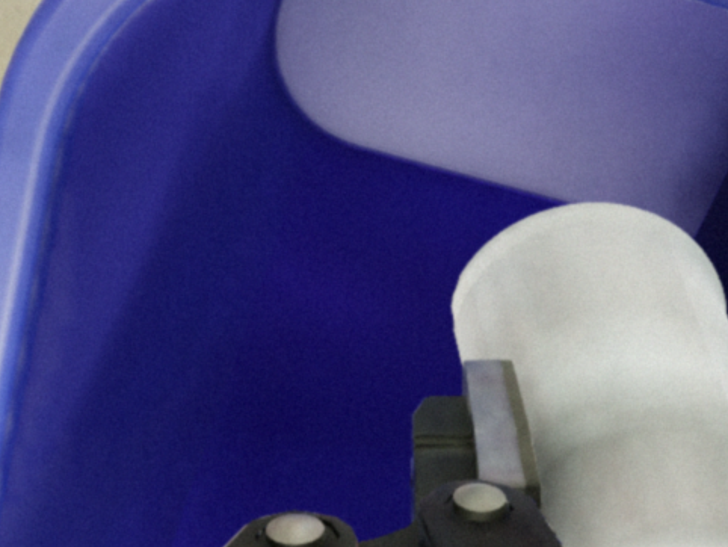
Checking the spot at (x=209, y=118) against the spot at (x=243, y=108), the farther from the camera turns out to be the spot at (x=243, y=108).
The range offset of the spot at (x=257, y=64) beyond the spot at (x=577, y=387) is 41.8 cm.
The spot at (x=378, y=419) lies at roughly 46.9 cm from the camera.
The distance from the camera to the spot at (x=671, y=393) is 15.5 cm.
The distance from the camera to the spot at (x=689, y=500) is 14.4 cm.
